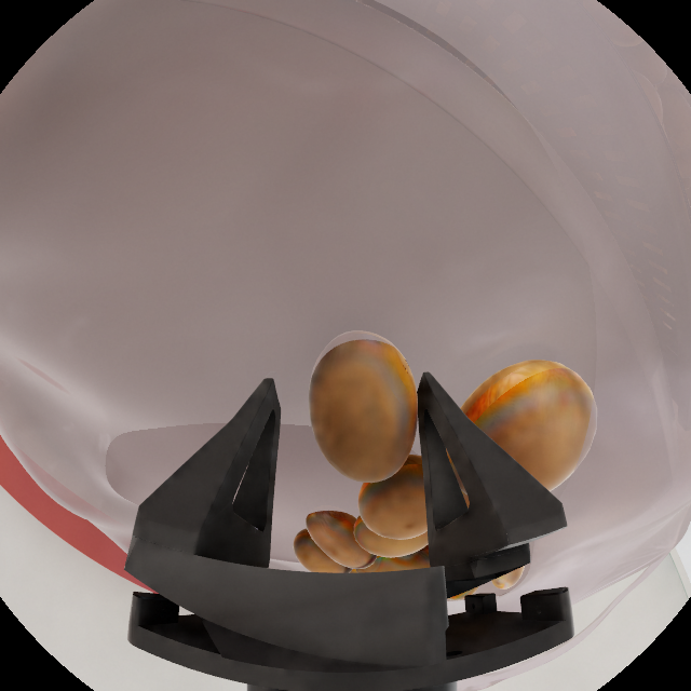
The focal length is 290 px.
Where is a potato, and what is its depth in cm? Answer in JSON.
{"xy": [382, 409], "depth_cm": 9.7}
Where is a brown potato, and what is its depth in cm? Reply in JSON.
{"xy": [341, 542], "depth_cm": 16.7}
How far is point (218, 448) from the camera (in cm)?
7.3
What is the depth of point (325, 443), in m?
0.111
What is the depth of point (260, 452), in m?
0.105
